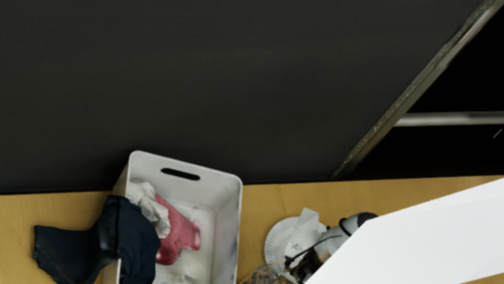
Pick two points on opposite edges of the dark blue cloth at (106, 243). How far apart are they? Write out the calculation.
True size ≈ 29.6 cm
Endpoints: (34, 239), (160, 246)
Size in the image = sqrt((160 - 34)^2 + (246 - 239)^2) = 126 px
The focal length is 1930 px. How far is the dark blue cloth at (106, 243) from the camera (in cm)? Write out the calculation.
Distance from the camera = focal length * true size / size in the image = 1930 * 29.6 / 126 = 453.4 cm
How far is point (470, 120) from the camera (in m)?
4.964
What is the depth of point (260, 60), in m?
4.335
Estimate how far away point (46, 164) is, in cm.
457.6
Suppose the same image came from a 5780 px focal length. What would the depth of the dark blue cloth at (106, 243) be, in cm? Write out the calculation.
Distance from the camera = focal length * true size / size in the image = 5780 * 29.6 / 126 = 1357.8 cm
